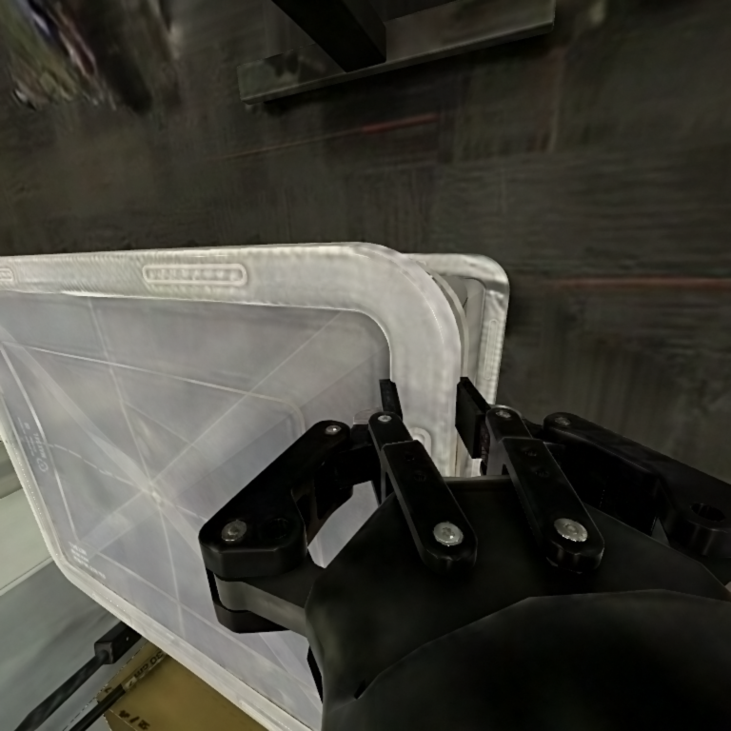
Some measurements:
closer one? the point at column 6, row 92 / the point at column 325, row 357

the point at column 325, row 357

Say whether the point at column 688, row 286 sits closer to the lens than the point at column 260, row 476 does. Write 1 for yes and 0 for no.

0

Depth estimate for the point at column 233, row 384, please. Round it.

9 inches

